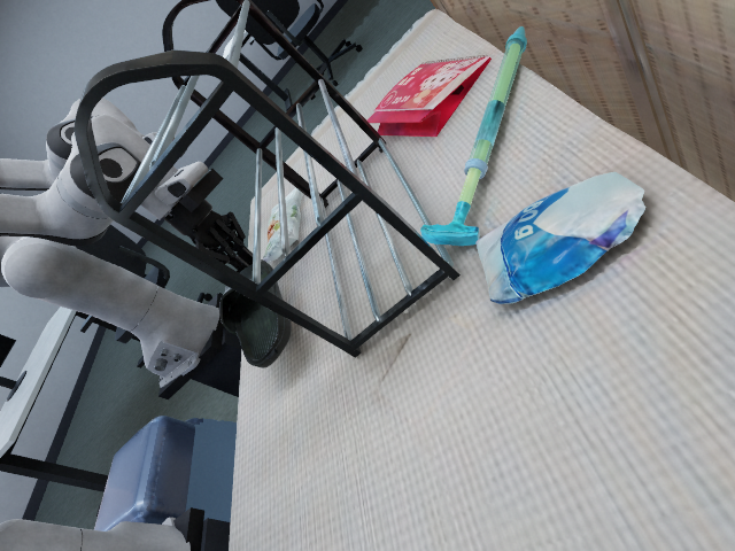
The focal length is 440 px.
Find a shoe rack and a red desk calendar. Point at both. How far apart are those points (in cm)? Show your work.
Shoe rack: pixel (151, 232), depth ~ 42.8 cm
Red desk calendar: pixel (449, 85), depth ~ 73.0 cm
Gap in the image plane ~ 44.7 cm
Depth gap = 73.0 - 42.8 = 30.2 cm
Distance = sqrt(gap in the image plane**2 + depth gap**2) = sqrt(44.7**2 + 30.2**2) = 53.9 cm
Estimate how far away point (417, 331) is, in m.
0.545
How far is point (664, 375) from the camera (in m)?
0.335
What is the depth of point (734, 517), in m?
0.271
